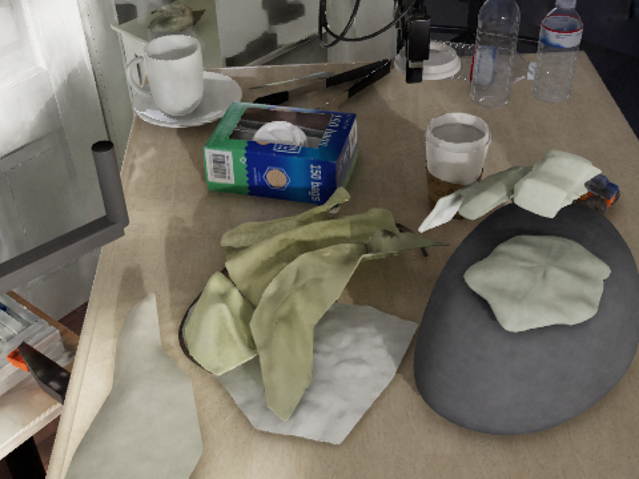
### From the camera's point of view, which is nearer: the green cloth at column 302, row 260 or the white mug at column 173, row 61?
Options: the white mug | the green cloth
the green cloth

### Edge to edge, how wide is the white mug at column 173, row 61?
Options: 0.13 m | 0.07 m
0.13 m

